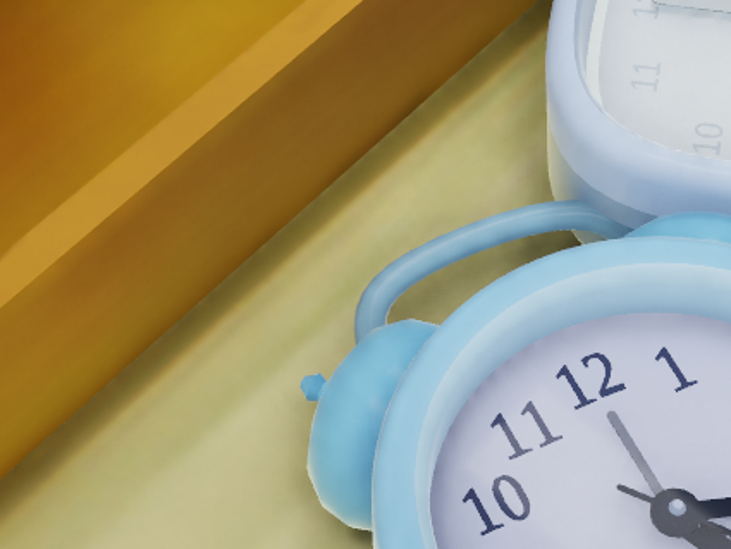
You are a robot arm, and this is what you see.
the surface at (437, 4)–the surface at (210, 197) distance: 5.6 cm
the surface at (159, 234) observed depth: 33.8 cm
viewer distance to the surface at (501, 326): 31.6 cm
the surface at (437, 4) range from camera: 36.7 cm
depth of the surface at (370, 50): 35.8 cm
